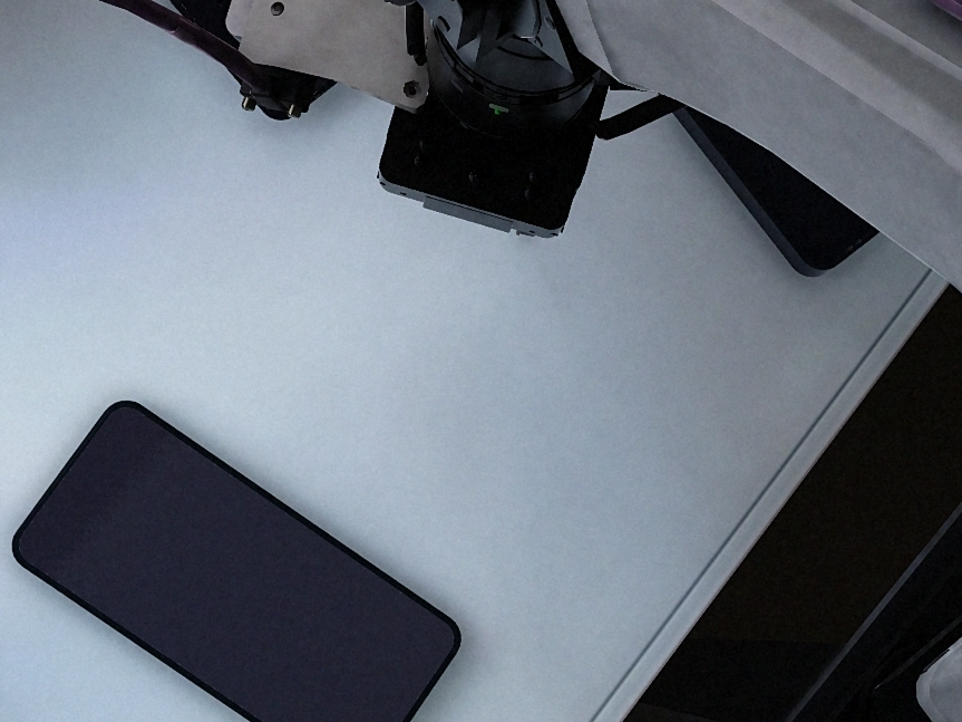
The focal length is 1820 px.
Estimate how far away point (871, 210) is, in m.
0.382
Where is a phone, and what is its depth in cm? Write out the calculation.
Location: (332, 668)
Edges: (60, 471), (414, 714)
Apparent size = sqrt((414 - 60)**2 + (714 - 471)**2) = 429 px
Real size ~ 16.6 cm
Distance = focal length * real size / apparent size = 1820 * 16.6 / 429 = 70.4 cm
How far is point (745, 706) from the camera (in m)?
0.939
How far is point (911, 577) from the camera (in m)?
0.751
